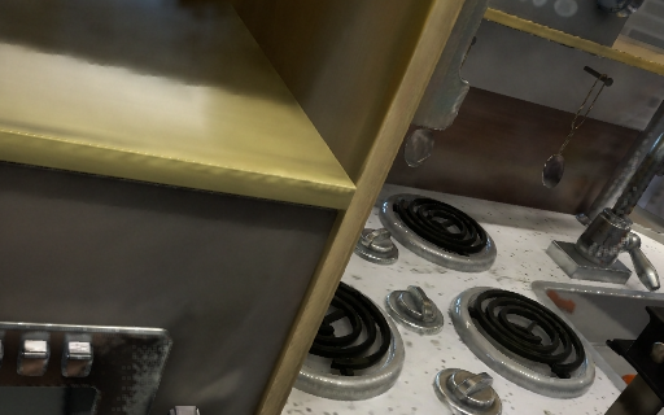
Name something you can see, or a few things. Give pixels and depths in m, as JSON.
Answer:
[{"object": "stove knob", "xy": [462, 383], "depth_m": 0.485}, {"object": "hanging spoon", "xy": [553, 171], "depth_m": 0.805}, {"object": "hob knob", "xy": [368, 239], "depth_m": 0.629}, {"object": "tap lever", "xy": [651, 283], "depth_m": 0.763}, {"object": "hanging utensil", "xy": [416, 140], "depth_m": 0.714}]

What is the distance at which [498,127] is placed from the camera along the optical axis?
816 millimetres

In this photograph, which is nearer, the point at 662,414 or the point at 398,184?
the point at 662,414

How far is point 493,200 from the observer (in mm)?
880

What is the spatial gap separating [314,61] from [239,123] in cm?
6.6

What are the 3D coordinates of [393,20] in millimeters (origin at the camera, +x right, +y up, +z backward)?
(26, 80, -289)

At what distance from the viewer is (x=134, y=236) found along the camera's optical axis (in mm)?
282

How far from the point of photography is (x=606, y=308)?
29.98 inches

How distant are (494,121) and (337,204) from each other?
0.553 metres

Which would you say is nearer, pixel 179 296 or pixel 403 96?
pixel 403 96

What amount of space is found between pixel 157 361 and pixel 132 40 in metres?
0.168

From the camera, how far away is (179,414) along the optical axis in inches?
13.47

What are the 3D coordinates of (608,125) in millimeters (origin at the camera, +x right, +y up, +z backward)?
(359, 107, -875)

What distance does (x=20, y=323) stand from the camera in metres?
0.286

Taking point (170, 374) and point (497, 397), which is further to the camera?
point (497, 397)

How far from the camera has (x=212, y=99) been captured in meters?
0.329

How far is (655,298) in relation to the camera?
31.05 inches

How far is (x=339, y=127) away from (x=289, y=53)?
0.290ft
